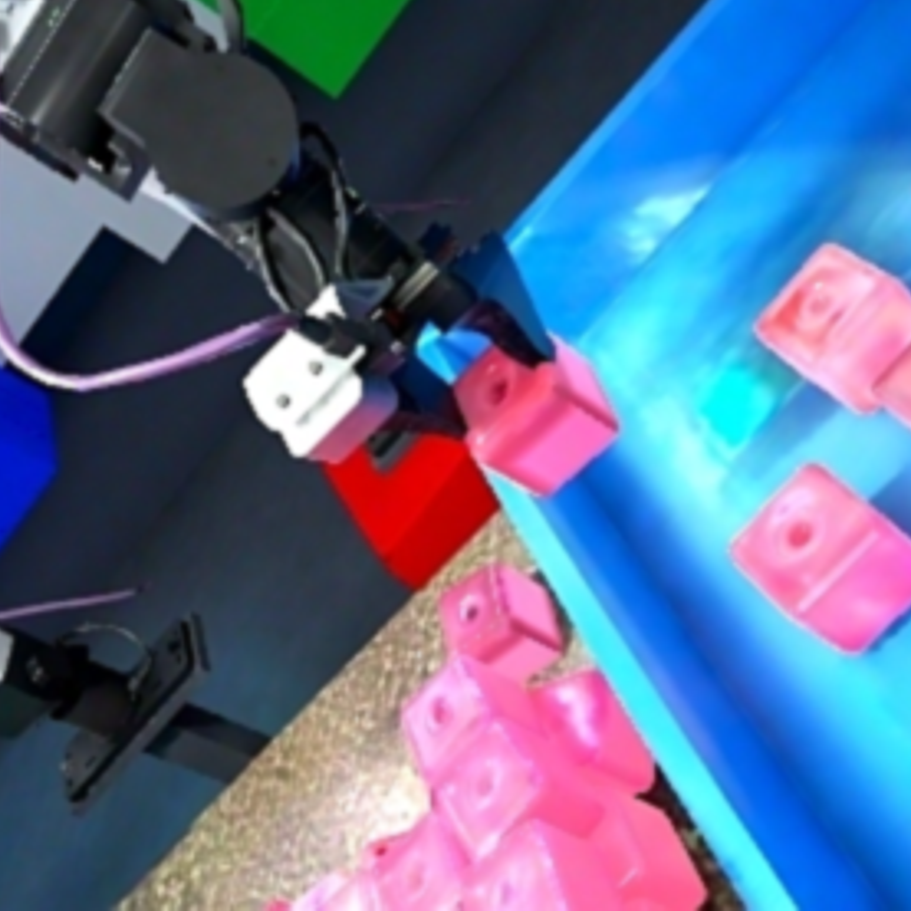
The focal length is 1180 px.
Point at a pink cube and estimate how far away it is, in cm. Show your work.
Position in the image: (564, 412)
Edge pixels: (480, 352), (581, 466)
Span in the image = √((581 - 480)² + (466 - 352)²) = 152 px
Real span ≈ 7.5 cm
Distance = focal length × real span / span in the image = 1180 × 7.5 / 152 = 58.2 cm
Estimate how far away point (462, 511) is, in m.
1.394
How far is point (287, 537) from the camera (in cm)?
252.6
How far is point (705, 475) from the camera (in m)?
0.657
